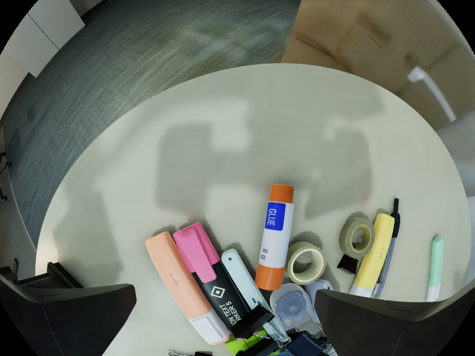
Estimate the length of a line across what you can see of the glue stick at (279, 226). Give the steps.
Physical size ~ 2.0 cm
Edges: (264, 224), (291, 228)
Size in the image = sqrt((291 - 264)**2 + (228 - 224)**2) = 27 px
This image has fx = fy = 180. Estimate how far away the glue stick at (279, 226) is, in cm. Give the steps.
Depth = focal length * physical size / size in the image = 180 * 2.0 / 27 = 13.3 cm
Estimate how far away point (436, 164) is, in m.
0.164
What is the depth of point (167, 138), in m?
0.154
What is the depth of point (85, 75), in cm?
101.8
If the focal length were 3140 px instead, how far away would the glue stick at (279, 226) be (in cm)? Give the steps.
Depth = focal length * physical size / size in the image = 3140 * 2.0 / 27 = 232.6 cm
